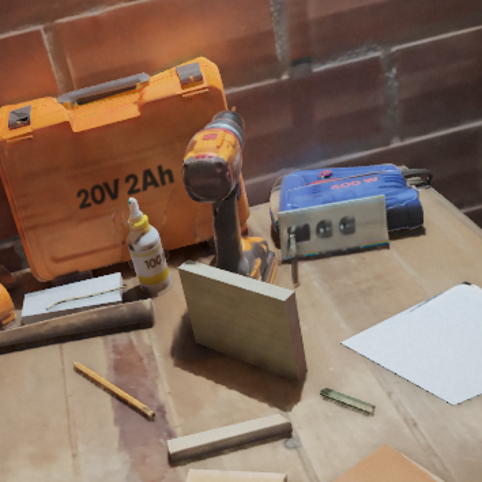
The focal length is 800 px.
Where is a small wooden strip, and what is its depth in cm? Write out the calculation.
Location: (217, 441)
Edge pixels: (170, 451), (288, 422)
Apparent size = √((288 - 170)² + (451 - 422)²) = 122 px
True size ≈ 12.4 cm
Depth = focal length × true size / apparent size = 800 × 12.4 / 122 = 81.3 cm
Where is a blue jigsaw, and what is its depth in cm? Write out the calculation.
Location: (316, 226)
Edge pixels: (271, 217), (419, 195)
Apparent size = √((419 - 271)² + (217 - 195)²) = 150 px
True size ≈ 20.0 cm
Depth = focal length × true size / apparent size = 800 × 20.0 / 150 = 106.7 cm
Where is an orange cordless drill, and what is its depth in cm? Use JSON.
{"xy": [215, 150], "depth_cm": 90.3}
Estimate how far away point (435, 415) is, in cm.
79.6
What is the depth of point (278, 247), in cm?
112.9
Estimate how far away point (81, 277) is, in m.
1.15
